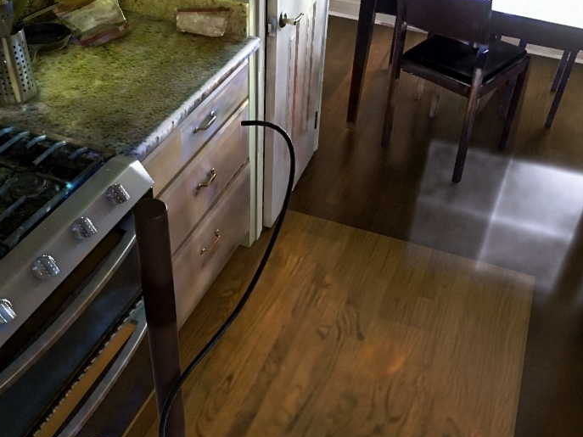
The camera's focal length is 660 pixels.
**Question:** What depth would a depth sensor at the camera report for the food bag near (108, 26)?
**Answer:** It's 2.03 m away.

**Question:** Distance of the spot at pixel (216, 124) from the lens?
**Answer:** 2.03 m or so.

**Question:** How far into the scene is the stove near (69, 142), counting from the camera?
**Answer:** That's 1.58 m.

**Question:** Could you estimate how far the spot at pixel (175, 25) is from the camera?
**Answer:** Depth: 2.16 m.

**Question:** How far does the spot at pixel (31, 6) lie from the point of view of this shot?
**Answer:** Looks like 2.04 m.

**Question:** How far does the camera sit from the spot at pixel (94, 367)?
**Answer:** 1.54 m or so.

